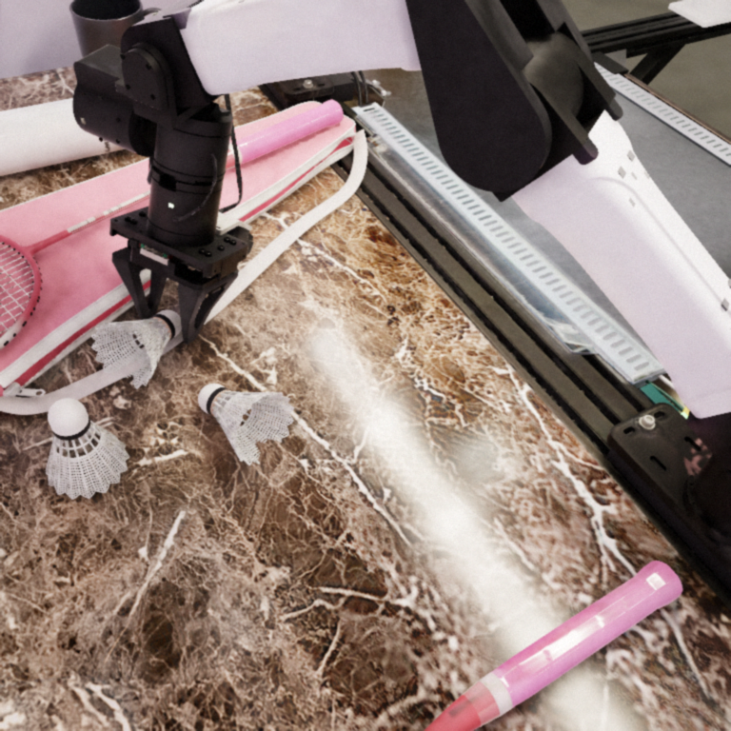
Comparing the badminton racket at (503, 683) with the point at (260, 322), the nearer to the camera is the badminton racket at (503, 683).
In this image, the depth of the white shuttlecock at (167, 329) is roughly 24.8 in.
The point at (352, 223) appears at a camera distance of 31.0 in.
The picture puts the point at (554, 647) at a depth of 18.2 in.
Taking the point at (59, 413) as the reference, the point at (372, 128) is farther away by 16.4 in.
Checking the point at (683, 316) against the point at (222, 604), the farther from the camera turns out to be the point at (222, 604).
